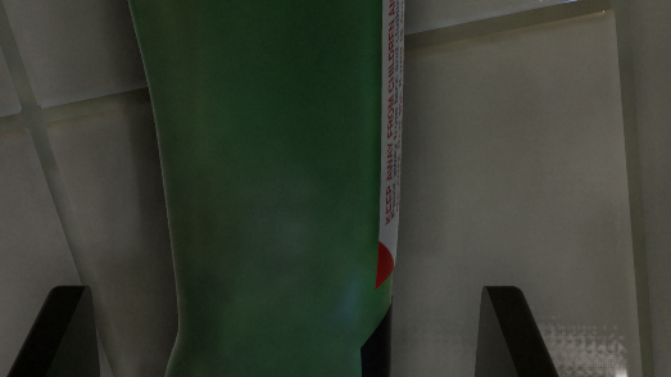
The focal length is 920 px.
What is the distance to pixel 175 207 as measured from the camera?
0.147 metres

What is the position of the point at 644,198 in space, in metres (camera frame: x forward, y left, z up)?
(0.174, -0.058, -0.002)

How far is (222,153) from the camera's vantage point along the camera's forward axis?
0.141 metres

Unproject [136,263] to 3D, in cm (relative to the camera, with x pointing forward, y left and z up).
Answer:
(17.6, 3.8, -1.4)

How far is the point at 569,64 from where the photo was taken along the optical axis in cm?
16.3

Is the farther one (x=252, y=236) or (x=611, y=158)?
(x=611, y=158)

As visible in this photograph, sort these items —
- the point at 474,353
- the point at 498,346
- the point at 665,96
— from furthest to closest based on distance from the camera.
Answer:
the point at 474,353 > the point at 665,96 > the point at 498,346

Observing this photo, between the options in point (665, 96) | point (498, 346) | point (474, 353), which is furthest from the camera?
point (474, 353)

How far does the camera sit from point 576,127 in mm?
167

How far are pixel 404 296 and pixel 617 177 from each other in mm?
46

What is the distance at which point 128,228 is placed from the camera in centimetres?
17.3

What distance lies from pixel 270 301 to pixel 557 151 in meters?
0.060

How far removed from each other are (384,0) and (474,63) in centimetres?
3.3

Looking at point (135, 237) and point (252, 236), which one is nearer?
point (252, 236)

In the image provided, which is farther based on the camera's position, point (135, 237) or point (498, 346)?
point (135, 237)

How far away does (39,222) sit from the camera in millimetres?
171

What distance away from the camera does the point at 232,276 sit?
149mm

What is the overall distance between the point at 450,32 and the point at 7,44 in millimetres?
77

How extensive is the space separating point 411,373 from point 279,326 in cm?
4.4

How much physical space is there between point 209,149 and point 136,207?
3.7cm

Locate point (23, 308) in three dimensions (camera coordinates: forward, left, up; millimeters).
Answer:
(179, 61, -23)

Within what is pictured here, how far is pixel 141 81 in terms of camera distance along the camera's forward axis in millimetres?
162

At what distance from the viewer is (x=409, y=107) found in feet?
0.541
